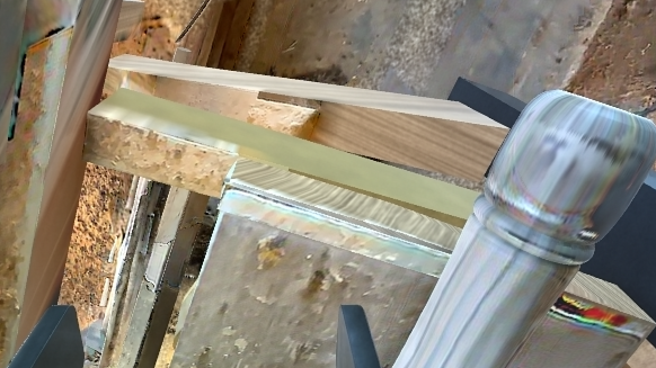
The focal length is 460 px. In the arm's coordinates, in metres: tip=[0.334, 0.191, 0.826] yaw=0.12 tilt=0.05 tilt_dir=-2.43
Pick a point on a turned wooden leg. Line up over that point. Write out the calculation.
Turned wooden leg: pixel (579, 191)
Where the gripper would land: (278, 25)
Error right in the image: about 0.142 m
Error up in the image: about 0.009 m (as if seen from straight overhead; perspective puts the point's pixel below the landing spot)
Image right, in the arm's axes = (cos(yaw), sin(yaw)) = (cos(0.12), sin(0.12)) = (0.993, 0.120)
Image up, in the arm's axes = (-sin(yaw), cos(yaw)) = (-0.120, 0.993)
Move = error right * image right + error up * image up = 0.142 * (0.993, 0.120) + 0.009 * (-0.120, 0.993) = (0.140, 0.026) m
Target = tip + move = (0.334, 0.191) + (0.140, 0.026) = (0.474, 0.217) m
Length of the move = sqrt(0.140^2 + 0.026^2) = 0.142 m
Lined up before the move (within 0.02 m)? 0.142 >= 0.02, so no
